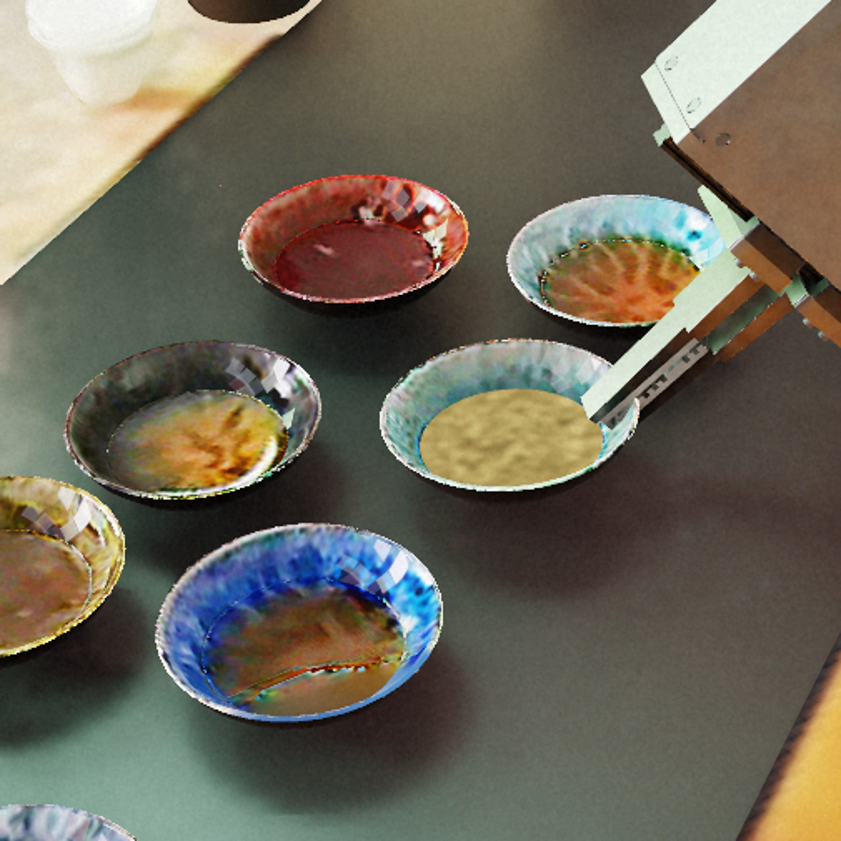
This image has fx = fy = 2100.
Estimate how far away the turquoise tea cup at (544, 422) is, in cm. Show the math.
True size: about 8.4 cm
Endpoints: (379, 422), (635, 422)
Size in the image = 635 - 379 = 256 px
Depth = focal length * true size / size in the image = 2100 * 8.4 / 256 = 68.9 cm
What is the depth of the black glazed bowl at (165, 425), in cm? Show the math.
True size: about 8.4 cm
Endpoints: (65, 425), (318, 425)
Size in the image = 318 - 65 = 253 px
Depth = focal length * true size / size in the image = 2100 * 8.4 / 253 = 69.7 cm
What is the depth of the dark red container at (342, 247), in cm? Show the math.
True size: about 8.3 cm
Endpoints: (238, 247), (464, 247)
Size in the image = 464 - 238 = 226 px
Depth = focal length * true size / size in the image = 2100 * 8.3 / 226 = 77.1 cm
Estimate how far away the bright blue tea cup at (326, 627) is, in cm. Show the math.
True size: about 8.5 cm
Endpoints: (156, 627), (441, 627)
Size in the image = 441 - 156 = 285 px
Depth = focal length * true size / size in the image = 2100 * 8.5 / 285 = 62.6 cm
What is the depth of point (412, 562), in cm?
64.1
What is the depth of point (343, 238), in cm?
79.7
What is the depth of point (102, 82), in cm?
88.8
